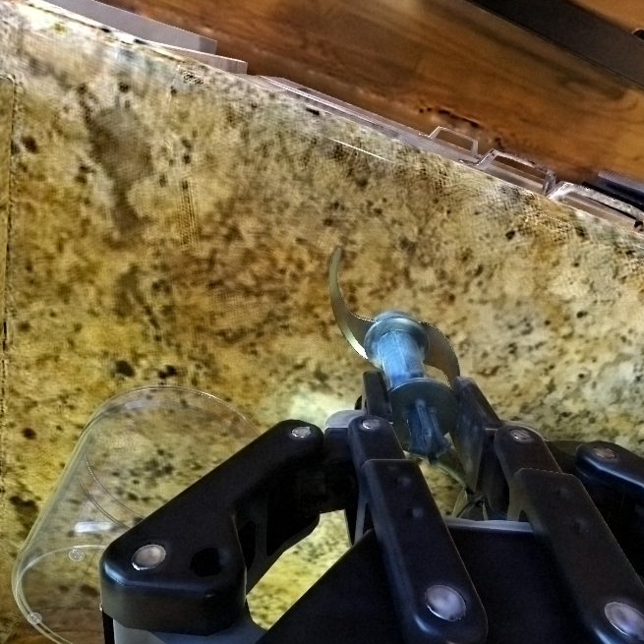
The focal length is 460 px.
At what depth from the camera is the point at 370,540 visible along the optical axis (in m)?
0.086

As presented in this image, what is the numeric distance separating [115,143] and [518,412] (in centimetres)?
28.3

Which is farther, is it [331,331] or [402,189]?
[331,331]

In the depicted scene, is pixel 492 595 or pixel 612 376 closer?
pixel 492 595

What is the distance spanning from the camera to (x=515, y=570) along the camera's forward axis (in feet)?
0.265

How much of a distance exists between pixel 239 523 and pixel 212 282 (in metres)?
0.187

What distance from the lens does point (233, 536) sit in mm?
82

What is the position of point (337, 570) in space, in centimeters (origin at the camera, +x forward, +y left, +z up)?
(8.0, -0.3, -4.2)

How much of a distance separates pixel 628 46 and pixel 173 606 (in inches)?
46.17

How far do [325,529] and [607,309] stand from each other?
249 mm

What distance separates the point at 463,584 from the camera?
0.069 meters

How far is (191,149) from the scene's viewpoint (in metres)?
0.228

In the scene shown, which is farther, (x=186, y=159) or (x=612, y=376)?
(x=612, y=376)

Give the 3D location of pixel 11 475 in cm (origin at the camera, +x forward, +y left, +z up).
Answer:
(34.6, 23.2, -11.4)

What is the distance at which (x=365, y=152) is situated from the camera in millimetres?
225

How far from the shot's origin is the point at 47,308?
27.6 cm

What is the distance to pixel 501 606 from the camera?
74mm
